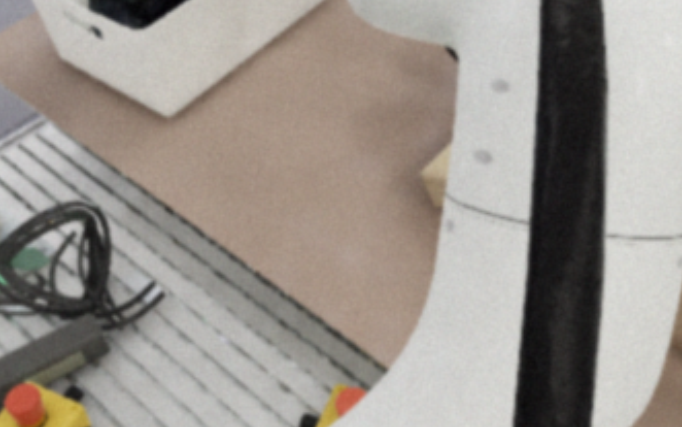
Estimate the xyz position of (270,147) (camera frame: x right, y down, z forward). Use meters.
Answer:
(-0.084, -0.080, 0.960)

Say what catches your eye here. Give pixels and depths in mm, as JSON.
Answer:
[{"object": "white plastic storage box", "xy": [161, 64], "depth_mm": 945}, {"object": "dark grey bar", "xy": [54, 362], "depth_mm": 877}]

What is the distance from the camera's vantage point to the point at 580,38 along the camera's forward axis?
0.678 ft

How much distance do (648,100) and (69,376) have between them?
78.5 cm

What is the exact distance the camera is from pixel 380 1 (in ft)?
1.264

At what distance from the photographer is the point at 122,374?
35.64 inches

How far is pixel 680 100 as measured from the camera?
303mm

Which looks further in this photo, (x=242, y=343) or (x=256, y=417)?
(x=242, y=343)

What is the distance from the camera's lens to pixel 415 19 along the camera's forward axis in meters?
0.386

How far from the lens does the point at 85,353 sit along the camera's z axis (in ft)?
2.943

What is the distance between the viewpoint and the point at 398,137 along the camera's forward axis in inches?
37.68

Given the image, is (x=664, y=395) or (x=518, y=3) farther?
(x=664, y=395)

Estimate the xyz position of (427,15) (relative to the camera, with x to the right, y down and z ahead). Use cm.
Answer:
(4.2, -9.5, 37.9)

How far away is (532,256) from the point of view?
0.588ft

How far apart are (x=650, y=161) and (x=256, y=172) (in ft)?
2.196

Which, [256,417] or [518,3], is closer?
[518,3]

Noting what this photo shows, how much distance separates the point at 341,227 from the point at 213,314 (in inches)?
8.06

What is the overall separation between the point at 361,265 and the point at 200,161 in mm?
251
